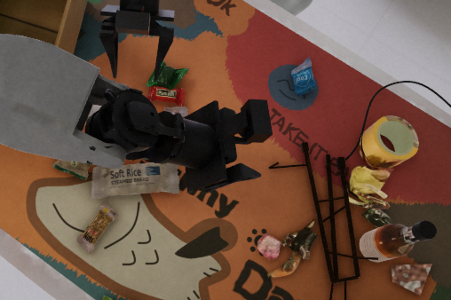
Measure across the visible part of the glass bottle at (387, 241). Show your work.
Physical size ~ 4.6 cm
Opposite edges: (382, 226), (394, 258)
Size in pixels = sqrt((394 - 382)**2 + (258 - 226)**2) = 34 px
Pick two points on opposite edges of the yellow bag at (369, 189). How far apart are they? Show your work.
Physical size ~ 6.6 cm
Opposite edges: (367, 207), (372, 167)
Size in pixels = sqrt((372 - 367)**2 + (207 - 167)**2) = 40 px
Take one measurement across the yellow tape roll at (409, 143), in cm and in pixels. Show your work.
Physical size ~ 7.8 cm
Opposite edges: (375, 121), (399, 164)
Size in pixels = sqrt((399 - 375)**2 + (164 - 121)**2) = 49 px
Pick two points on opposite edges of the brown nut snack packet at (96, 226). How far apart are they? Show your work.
Physical size ~ 7.3 cm
Opposite edges: (82, 247), (111, 207)
Size in pixels = sqrt((111 - 82)**2 + (247 - 207)**2) = 49 px
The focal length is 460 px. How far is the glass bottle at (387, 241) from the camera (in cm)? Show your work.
Distance from the camera = focal length * physical size / size in pixels = 460 * 4.6 / 34 = 62.2 cm
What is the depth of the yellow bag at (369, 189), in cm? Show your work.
Distance from the camera = focal length * physical size / size in pixels = 460 * 6.6 / 40 = 75.9 cm
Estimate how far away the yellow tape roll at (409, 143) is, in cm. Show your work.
Distance from the camera = focal length * physical size / size in pixels = 460 * 7.8 / 49 = 73.2 cm
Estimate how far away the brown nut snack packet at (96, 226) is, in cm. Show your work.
Distance from the camera = focal length * physical size / size in pixels = 460 * 7.3 / 49 = 68.5 cm
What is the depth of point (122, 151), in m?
0.48
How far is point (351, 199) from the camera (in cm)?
73.3
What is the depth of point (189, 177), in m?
0.59
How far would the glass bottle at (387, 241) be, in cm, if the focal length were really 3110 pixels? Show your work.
Distance from the camera = focal length * physical size / size in pixels = 3110 * 4.6 / 34 = 420.8 cm
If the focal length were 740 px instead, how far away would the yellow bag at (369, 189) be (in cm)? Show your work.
Distance from the camera = focal length * physical size / size in pixels = 740 * 6.6 / 40 = 122.1 cm
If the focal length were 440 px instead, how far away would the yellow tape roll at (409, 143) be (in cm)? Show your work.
Distance from the camera = focal length * physical size / size in pixels = 440 * 7.8 / 49 = 70.0 cm
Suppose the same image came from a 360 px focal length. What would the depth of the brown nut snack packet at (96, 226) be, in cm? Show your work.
Distance from the camera = focal length * physical size / size in pixels = 360 * 7.3 / 49 = 53.6 cm
